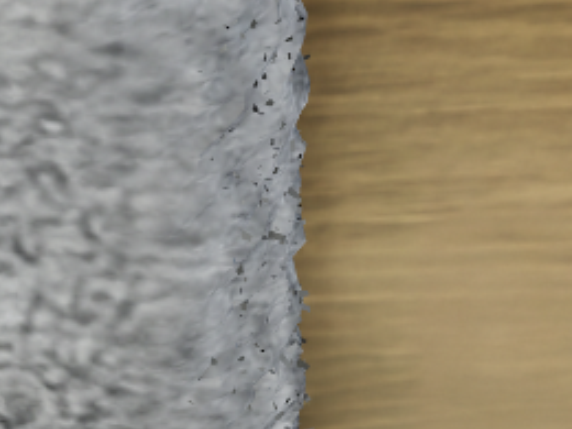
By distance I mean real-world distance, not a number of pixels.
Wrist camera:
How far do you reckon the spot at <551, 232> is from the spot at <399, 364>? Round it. ~0.02 m
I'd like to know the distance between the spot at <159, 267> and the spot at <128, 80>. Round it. ~0.02 m
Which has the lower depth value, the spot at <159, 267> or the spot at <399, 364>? The spot at <159, 267>
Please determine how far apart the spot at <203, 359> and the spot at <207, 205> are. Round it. ~0.02 m
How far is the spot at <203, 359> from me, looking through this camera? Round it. ~0.15 m
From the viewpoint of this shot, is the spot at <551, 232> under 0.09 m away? No
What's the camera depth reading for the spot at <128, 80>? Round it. ~0.13 m
